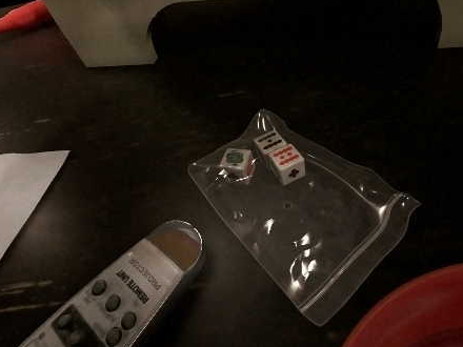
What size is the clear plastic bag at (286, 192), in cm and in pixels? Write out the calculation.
Real size ≈ 10.3 cm
Edge pixels: (230, 143), (373, 269)
Apparent size = √((373 − 230)² + (269 − 143)²) = 191 px
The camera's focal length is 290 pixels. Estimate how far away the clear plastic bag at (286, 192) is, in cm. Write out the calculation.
Depth = focal length × real size ÷ apparent size = 290 × 10.3 ÷ 191 = 15.6 cm
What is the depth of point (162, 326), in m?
0.134
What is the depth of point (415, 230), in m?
0.143
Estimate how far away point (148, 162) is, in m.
0.203
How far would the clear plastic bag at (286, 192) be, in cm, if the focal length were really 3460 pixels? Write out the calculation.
Depth = focal length × real size ÷ apparent size = 3460 × 10.3 ÷ 191 = 186.6 cm
